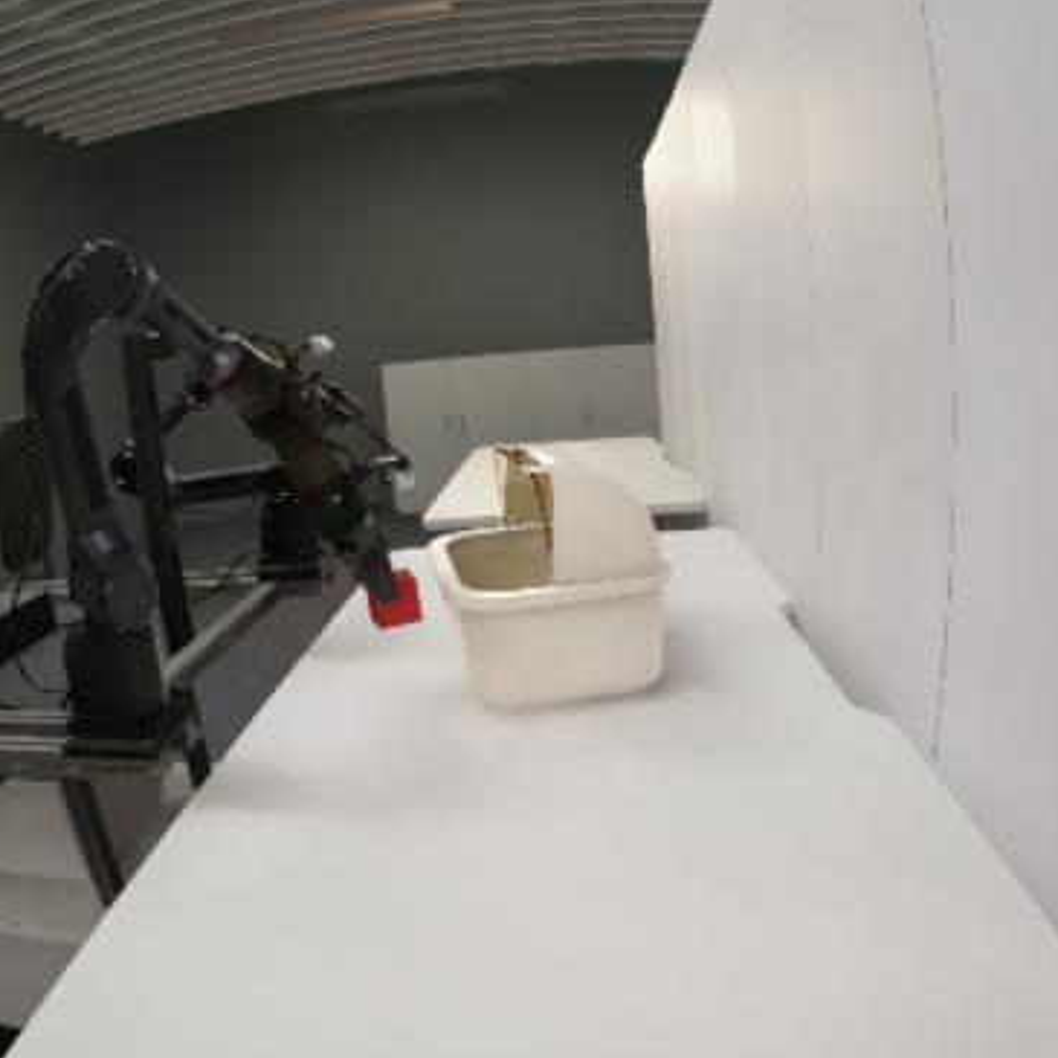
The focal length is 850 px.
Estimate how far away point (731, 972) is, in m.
0.492
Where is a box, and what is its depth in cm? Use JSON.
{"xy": [555, 621], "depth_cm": 89.5}
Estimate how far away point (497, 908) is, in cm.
58.1
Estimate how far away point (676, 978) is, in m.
0.493
